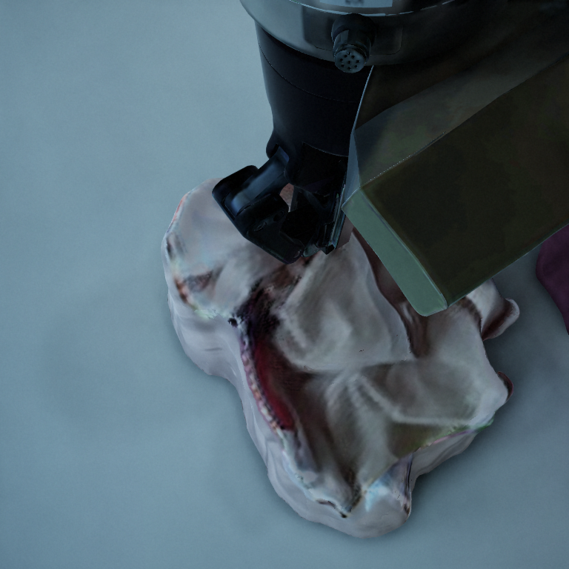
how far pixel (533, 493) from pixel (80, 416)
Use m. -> 0.265 metres
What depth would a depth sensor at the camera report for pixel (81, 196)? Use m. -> 0.423 metres
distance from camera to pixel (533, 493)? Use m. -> 0.314 metres
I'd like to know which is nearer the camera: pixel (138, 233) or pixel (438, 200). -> pixel (438, 200)
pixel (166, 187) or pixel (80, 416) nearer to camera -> pixel (80, 416)
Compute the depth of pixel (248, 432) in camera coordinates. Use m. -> 0.343 metres
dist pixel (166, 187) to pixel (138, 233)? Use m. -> 0.040 metres
